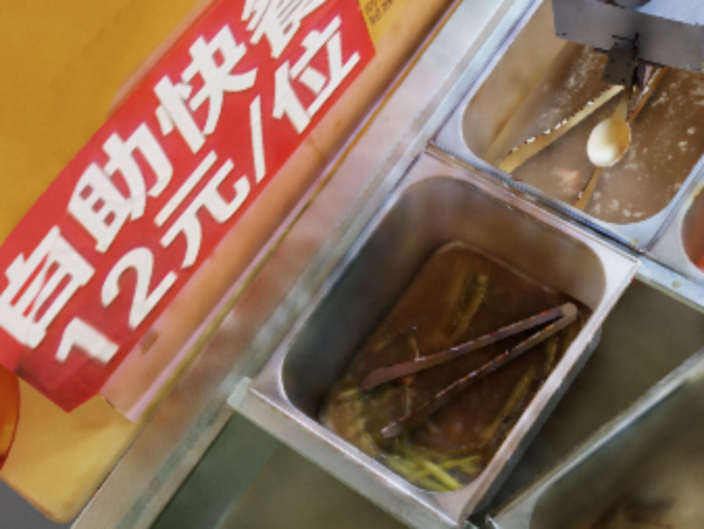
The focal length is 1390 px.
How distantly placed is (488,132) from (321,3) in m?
0.300

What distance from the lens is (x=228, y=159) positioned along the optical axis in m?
1.404

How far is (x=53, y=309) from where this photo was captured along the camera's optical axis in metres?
1.291

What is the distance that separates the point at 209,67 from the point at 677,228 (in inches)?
19.42

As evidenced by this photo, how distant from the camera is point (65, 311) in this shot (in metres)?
1.309

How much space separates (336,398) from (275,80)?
0.376 m

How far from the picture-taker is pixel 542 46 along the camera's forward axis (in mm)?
1609

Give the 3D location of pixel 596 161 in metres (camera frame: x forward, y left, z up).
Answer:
(1.434, -0.245, 0.104)

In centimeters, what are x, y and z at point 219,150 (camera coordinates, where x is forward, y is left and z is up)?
(138.5, 13.2, 11.3)

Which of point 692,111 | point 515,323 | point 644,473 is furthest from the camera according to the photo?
point 692,111

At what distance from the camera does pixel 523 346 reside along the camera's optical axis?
4.986 ft

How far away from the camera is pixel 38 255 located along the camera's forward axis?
1.234 m

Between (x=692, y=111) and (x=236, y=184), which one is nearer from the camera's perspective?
(x=236, y=184)

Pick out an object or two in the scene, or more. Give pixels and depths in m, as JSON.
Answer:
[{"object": "serving spoon", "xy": [602, 142], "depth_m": 1.445}, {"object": "steel tray", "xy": [500, 273], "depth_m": 1.581}]

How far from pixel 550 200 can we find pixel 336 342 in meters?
0.276

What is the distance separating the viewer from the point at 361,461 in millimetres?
1381

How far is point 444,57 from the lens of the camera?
5.078ft

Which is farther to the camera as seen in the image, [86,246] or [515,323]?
[515,323]
